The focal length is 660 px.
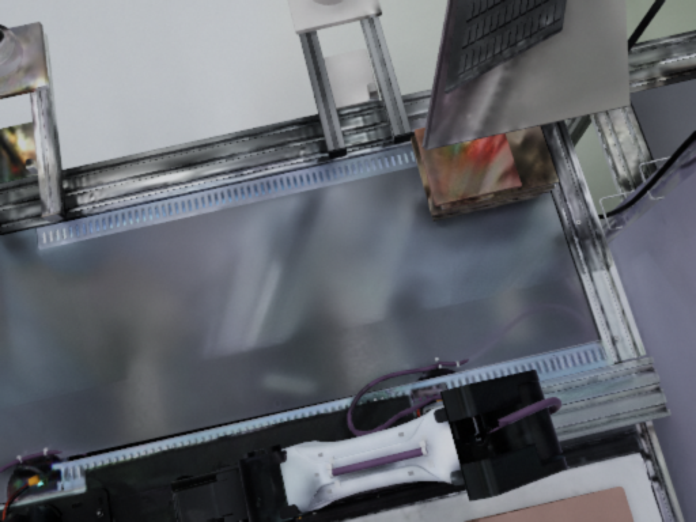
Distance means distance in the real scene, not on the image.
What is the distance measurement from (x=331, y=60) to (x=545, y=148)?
0.401m

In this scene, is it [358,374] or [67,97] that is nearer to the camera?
[358,374]

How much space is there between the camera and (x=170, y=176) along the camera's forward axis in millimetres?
1103

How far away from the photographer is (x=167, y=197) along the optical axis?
1.097 m

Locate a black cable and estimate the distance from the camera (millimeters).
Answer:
[668,163], 826 millimeters

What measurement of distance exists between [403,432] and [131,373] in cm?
58.1

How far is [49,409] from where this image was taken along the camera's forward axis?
1.007 m

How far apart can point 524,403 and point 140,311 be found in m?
0.662

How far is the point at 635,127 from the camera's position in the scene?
110.1 centimetres

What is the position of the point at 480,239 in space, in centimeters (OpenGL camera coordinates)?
(21.0, 3.3, -105.2)

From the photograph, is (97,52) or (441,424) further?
(97,52)

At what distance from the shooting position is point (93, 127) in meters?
1.996

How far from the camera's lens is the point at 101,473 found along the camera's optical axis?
0.981 meters

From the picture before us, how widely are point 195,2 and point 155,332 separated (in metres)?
1.430

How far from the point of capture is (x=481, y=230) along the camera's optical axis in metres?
1.056

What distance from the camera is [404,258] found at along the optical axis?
104.9 centimetres

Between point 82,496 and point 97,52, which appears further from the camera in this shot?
point 97,52

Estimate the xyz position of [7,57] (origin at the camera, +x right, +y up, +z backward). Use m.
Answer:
(-0.564, 0.337, -1.098)
